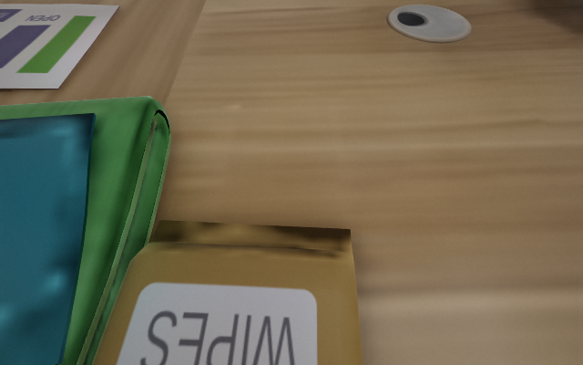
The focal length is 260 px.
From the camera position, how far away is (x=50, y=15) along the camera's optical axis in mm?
239

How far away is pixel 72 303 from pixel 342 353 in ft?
0.25

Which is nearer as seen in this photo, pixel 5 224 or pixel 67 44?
pixel 5 224

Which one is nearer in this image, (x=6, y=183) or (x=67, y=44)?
(x=6, y=183)

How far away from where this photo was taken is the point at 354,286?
7.9 cm

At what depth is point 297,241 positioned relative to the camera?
0.10 metres

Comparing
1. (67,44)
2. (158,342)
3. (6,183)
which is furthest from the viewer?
(67,44)

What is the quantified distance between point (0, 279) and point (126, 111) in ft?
0.25

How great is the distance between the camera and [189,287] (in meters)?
0.07

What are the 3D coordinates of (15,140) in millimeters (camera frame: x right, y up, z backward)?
(-111, 17, -104)

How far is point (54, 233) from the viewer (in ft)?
0.28

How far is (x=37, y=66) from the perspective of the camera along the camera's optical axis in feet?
0.63

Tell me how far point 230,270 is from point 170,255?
0.78 inches

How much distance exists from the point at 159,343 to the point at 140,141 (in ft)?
0.27

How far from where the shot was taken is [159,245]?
89 mm

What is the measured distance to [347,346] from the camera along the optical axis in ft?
0.22

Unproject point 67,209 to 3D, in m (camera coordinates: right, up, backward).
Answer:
(-0.077, -0.009, -0.089)
